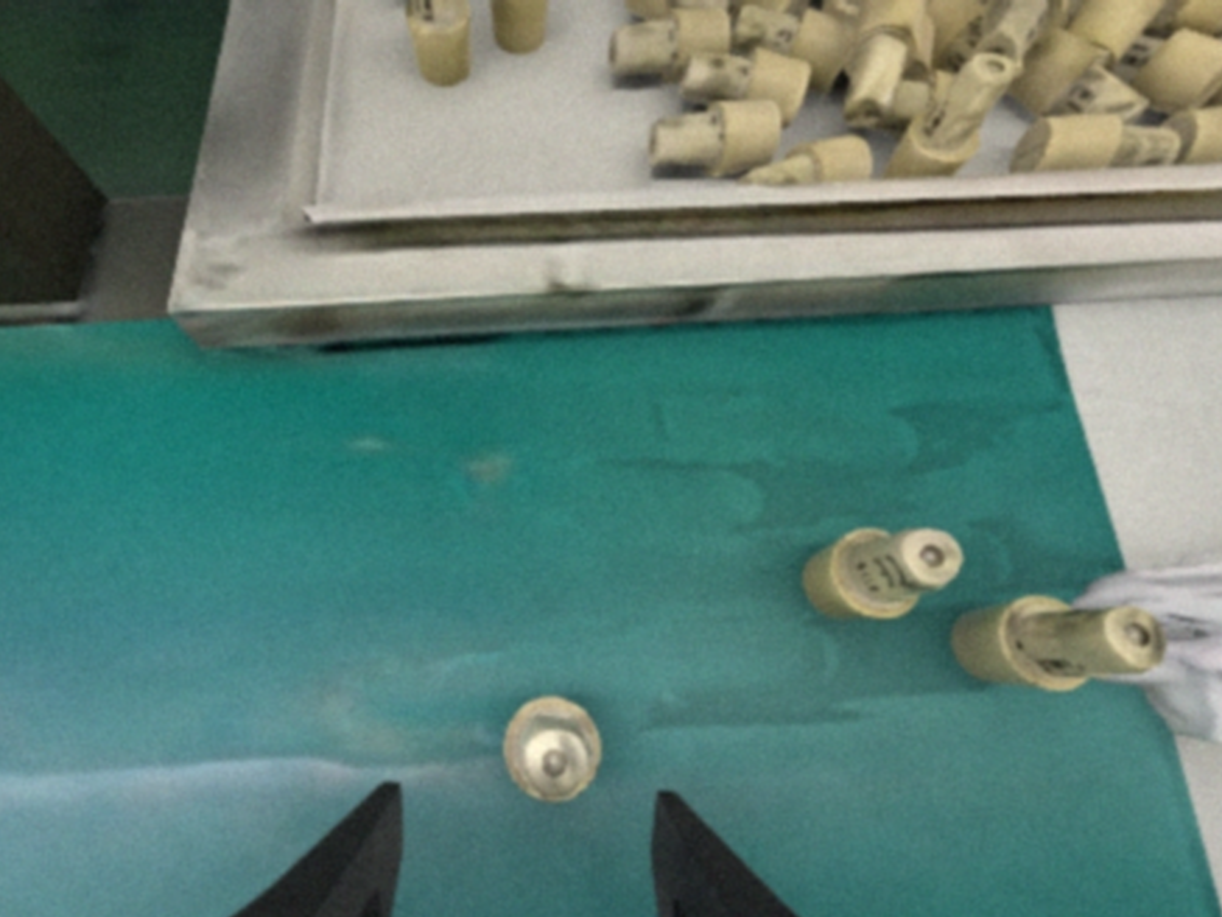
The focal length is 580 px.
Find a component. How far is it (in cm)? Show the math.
Position in the image: (829, 580)
Opposite edges: (802, 574), (956, 574)
Apparent size = 956 − 802 = 154 px
Actual size ≈ 3.9 cm
Depth = focal length × actual size ÷ apparent size = 580 × 3.9 ÷ 154 = 14.7 cm
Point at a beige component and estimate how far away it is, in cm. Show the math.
Position in the image: (762, 74)
Opposite edges: (685, 63), (802, 97)
Apparent size = √((802 − 685)² + (97 − 63)²) = 122 px
Actual size ≈ 4.0 cm
Depth = focal length × actual size ÷ apparent size = 580 × 4.0 ÷ 122 = 19.0 cm
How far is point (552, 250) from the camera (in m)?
0.170
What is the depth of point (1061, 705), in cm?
15.3
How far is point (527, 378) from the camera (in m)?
0.182
